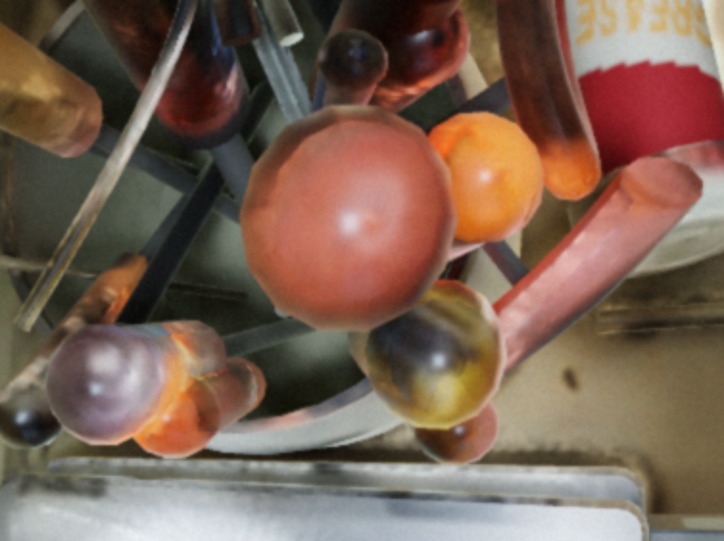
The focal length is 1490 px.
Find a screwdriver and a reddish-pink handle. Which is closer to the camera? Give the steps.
Screwdriver: at (327, 190), depth ≈ 23.9 cm
Reddish-pink handle: at (621, 238), depth ≈ 29.0 cm
Compare the depths: 23.9 < 29.0
Answer: screwdriver
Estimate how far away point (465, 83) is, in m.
0.359
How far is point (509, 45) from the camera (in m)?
0.285
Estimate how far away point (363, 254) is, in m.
0.241
